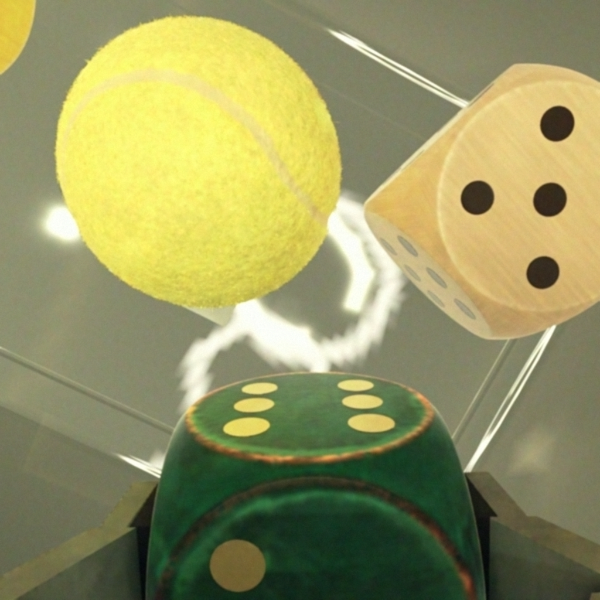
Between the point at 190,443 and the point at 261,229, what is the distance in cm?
4.0

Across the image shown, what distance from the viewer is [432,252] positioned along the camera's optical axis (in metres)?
0.089

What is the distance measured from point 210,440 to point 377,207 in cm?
6.5

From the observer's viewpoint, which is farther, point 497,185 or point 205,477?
point 497,185

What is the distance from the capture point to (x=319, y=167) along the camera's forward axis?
3.28 inches

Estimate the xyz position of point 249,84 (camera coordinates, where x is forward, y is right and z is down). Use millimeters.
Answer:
(73, -9, -38)

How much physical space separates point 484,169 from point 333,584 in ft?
0.259

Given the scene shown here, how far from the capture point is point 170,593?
5.9 centimetres

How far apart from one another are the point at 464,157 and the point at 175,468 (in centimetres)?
7.9

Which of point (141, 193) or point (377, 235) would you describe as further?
point (377, 235)

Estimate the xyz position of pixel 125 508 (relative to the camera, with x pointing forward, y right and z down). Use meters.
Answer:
(0.073, -0.030, 0.037)

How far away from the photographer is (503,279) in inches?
3.44

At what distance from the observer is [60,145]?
0.269ft

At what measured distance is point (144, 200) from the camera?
72 millimetres

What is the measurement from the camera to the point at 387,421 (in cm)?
7.1

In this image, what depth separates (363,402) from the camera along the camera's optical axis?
8.0cm
